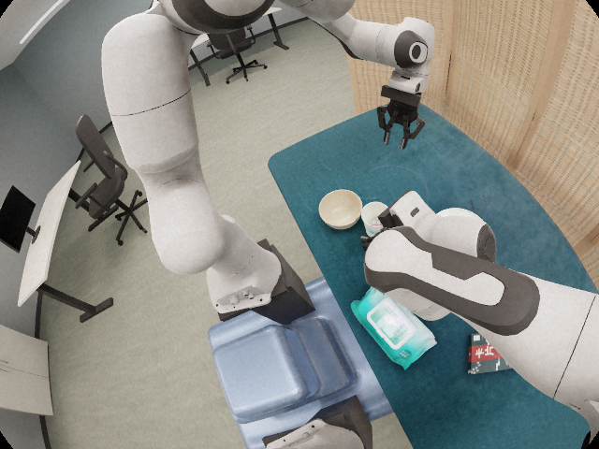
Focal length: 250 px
Q1. Any idea how far the surface at (396, 405) is from the beige bowl at pixel (345, 212)?
A1. 52.0 centimeters

Q2. Depth to the surface at (239, 23), please.
A2. 17.4 centimeters

Q3. Where along the depth axis is the beige bowl at pixel (345, 212), counting from the camera?
A3. 70.0 centimeters

Q4. What is the depth value of the surface at (305, 198)?
A4. 77.1 centimeters

Q5. Which is nearer to the camera, would you say: the surface at (441, 206) or the surface at (152, 87)?
A5. the surface at (152, 87)

